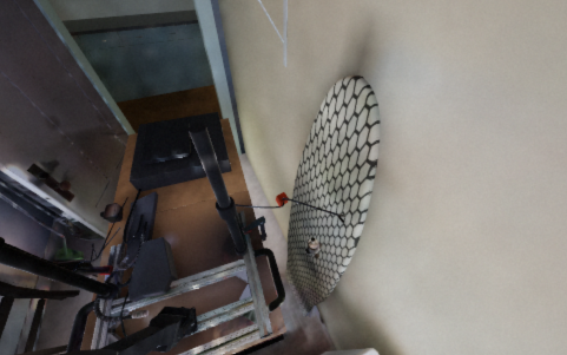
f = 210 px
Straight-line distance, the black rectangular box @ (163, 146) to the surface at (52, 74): 0.78 m.
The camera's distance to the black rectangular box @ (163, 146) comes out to 1.03 m.
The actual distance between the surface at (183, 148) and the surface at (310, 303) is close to 1.08 m.
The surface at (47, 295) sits 1.32 m from the camera.
